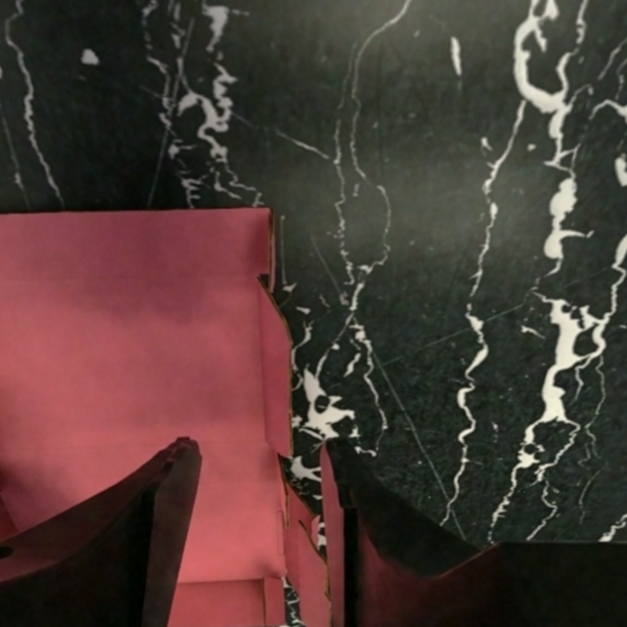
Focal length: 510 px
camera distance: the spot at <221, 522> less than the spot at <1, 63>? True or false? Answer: False
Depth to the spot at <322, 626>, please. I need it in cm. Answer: Roughly 22.3 centimeters.
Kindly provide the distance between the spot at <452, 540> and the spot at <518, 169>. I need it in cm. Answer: Roughly 12.6 centimeters.
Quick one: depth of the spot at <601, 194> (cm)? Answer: Depth: 17.0 centimeters.
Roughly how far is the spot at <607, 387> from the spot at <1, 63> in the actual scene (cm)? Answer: It comes to 24.6 centimeters.
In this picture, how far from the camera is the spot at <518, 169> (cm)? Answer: 16.4 centimeters or so.
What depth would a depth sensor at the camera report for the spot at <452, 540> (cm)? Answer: That's 7.9 centimeters.
